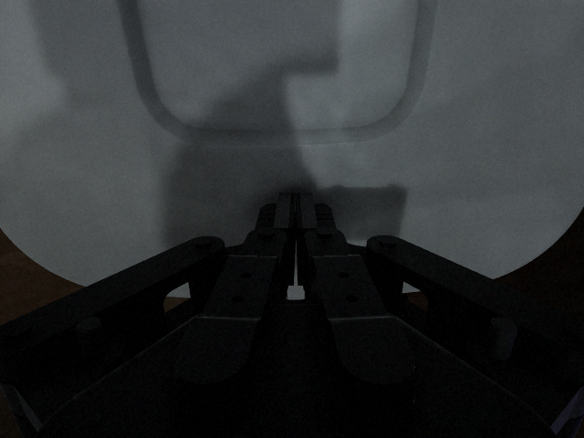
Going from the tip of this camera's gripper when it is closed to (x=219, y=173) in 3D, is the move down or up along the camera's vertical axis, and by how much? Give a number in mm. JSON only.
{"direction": "up", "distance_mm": 19}

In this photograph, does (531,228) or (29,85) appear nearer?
(29,85)

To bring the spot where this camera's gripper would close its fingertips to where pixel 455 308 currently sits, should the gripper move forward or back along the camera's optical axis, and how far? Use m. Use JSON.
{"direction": "back", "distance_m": 0.065}

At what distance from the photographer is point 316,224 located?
0.412ft

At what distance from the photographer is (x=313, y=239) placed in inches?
4.48

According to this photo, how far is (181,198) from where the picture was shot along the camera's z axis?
159 mm

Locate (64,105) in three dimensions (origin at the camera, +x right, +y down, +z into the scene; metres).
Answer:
(-0.085, -0.042, 0.142)

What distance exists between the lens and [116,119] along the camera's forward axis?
14.4 centimetres

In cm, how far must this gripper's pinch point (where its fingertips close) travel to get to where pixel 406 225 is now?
4.9

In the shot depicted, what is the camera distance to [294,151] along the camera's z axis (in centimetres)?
14.9

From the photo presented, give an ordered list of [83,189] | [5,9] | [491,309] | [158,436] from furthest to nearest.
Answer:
[83,189]
[5,9]
[491,309]
[158,436]

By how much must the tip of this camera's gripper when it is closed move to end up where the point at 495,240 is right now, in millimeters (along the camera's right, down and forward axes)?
(89, 9, 15)

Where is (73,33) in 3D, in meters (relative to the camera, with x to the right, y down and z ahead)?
(-0.075, -0.063, 0.130)

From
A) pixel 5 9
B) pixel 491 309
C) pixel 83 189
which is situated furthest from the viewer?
pixel 83 189

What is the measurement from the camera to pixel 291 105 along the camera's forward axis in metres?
0.144

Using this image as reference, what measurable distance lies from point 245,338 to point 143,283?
0.134 feet

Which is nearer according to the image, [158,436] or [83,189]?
[158,436]

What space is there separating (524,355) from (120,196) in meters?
0.149

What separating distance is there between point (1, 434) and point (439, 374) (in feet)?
6.715

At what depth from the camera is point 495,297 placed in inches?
3.42

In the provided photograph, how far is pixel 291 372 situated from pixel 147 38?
12.3 cm

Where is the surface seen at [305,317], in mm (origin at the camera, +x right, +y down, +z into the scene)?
(3, 21, 83)

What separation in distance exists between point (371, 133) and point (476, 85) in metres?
0.040

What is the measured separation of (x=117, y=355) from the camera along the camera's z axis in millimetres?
82

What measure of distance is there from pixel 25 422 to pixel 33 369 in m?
0.014

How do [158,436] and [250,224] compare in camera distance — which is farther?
[250,224]

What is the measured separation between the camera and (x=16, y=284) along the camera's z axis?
1.040m
